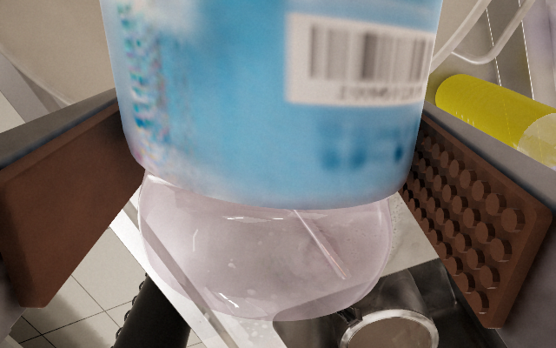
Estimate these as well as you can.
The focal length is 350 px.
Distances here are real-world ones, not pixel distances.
The estimated distance from the point at [477, 336] to the point at [438, 152] is 43.1 inches.
With the point at [440, 285] set to zero depth, the point at [2, 102] sits at 14.4 inches.
The image puts the point at [438, 152] at a depth of 2.6 inches.
The real-world distance between the point at [2, 102] and the point at [102, 178] is approximately 67.1 inches.
